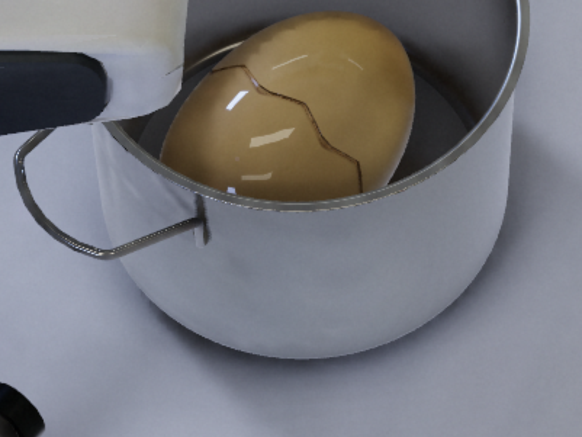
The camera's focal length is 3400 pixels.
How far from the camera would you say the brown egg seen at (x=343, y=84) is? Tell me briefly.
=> 71.3 centimetres from the camera.
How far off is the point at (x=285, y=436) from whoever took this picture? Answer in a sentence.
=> The depth is 72.2 centimetres.
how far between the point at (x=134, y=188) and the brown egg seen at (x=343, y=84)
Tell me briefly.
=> About 5.1 centimetres.
